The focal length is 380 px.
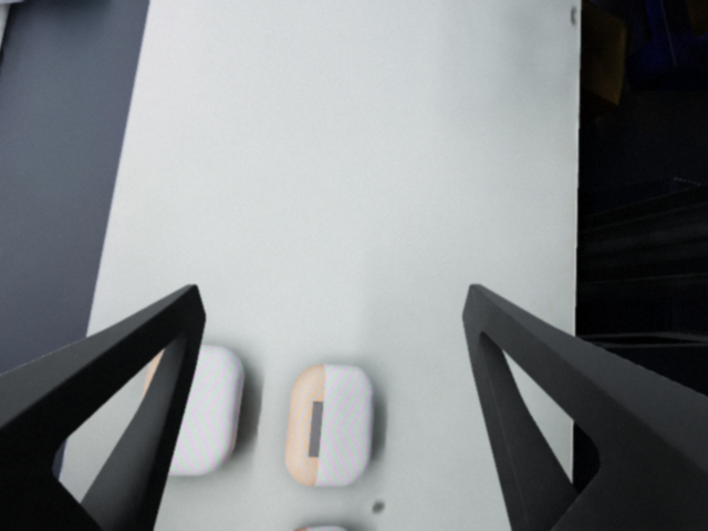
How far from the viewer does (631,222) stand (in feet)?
1.477

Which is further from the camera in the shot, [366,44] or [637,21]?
[637,21]

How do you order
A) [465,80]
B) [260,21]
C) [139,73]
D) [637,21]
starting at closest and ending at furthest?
1. [139,73]
2. [260,21]
3. [465,80]
4. [637,21]

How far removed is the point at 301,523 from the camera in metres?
0.206

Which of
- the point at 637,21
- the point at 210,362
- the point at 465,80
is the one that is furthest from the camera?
the point at 637,21

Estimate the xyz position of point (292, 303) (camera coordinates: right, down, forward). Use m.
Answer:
(-0.036, 0.022, 0.218)

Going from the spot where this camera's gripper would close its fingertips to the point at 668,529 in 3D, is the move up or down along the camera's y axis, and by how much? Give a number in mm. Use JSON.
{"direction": "down", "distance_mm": 23}

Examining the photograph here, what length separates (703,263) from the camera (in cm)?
36.1

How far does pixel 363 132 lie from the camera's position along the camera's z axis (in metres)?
0.242

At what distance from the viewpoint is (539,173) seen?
0.274 metres

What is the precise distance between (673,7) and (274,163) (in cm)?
164.2

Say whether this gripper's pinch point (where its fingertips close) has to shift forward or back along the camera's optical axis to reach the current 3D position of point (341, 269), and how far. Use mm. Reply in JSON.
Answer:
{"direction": "forward", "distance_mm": 110}

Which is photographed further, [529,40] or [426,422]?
[529,40]

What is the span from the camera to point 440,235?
0.248m

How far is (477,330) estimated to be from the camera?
11.0 cm

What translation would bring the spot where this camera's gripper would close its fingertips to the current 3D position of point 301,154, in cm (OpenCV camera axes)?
(-2.6, -7.8, 11.1)

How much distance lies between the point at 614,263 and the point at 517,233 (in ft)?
0.931

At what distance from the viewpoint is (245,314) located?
0.210 metres

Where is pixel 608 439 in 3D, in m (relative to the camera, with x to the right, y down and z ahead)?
(0.039, 0.027, 0.060)

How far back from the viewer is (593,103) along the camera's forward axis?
1.029m

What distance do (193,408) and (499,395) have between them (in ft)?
0.471

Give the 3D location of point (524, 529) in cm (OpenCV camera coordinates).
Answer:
(3.8, 5.9, 8.6)

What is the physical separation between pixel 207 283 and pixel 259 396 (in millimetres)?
68

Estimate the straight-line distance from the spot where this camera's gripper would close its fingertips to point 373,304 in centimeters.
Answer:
11.5

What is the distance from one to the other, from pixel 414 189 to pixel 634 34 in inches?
66.10

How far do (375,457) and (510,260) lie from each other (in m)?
0.153

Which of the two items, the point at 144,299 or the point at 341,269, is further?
the point at 341,269
